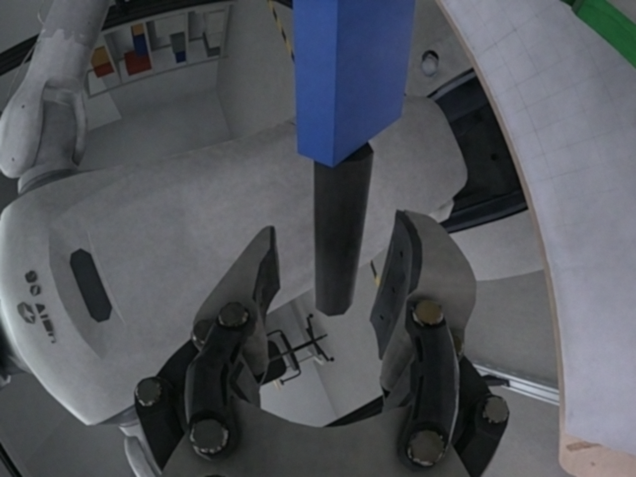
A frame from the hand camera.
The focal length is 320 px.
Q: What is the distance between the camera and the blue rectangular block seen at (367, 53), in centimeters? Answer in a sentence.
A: Its depth is about 8.1 cm.
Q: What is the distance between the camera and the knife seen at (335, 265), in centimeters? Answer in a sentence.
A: Its depth is about 13.6 cm.
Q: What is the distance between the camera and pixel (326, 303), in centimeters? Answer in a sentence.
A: Its depth is about 15.8 cm.
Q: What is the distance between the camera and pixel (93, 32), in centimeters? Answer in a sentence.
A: Its depth is about 30.3 cm.
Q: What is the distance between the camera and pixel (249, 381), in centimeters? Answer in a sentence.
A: Its depth is about 8.2 cm.
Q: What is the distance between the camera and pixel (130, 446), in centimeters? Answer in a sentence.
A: Its depth is about 30.0 cm.
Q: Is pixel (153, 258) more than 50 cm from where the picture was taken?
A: nope
